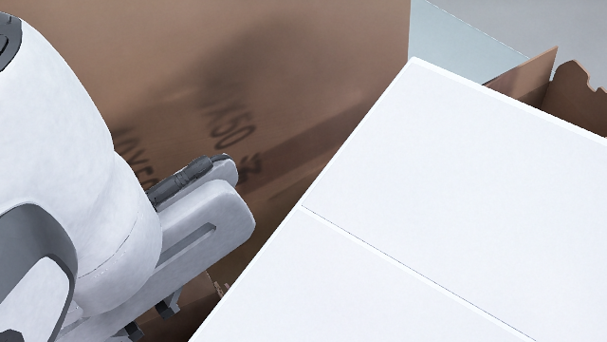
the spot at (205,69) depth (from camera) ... 48 cm
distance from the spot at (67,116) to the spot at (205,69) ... 22 cm
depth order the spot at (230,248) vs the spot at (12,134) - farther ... the spot at (230,248)
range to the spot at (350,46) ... 55 cm
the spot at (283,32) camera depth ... 50 cm
